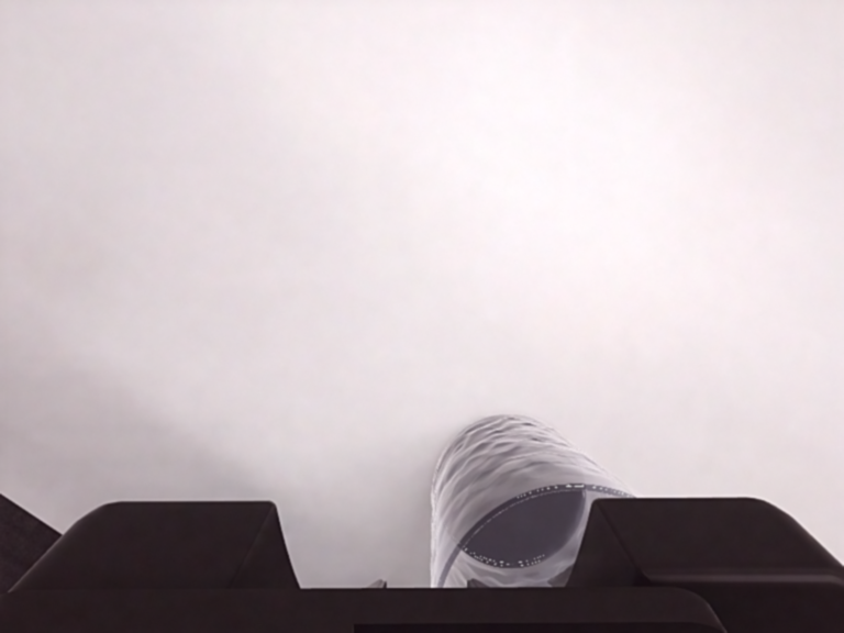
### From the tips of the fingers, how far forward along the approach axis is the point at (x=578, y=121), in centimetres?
Looks like 13.1 cm.

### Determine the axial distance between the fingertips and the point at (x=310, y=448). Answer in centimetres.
8.1 cm.

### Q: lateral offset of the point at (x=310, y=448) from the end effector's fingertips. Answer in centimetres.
About 5.5 cm left, I think.

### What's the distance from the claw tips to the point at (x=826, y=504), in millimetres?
206 mm.

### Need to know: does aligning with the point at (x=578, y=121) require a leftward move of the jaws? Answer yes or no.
No

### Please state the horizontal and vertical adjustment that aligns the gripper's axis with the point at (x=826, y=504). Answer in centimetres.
Go 19.2 cm right and 2.8 cm down.

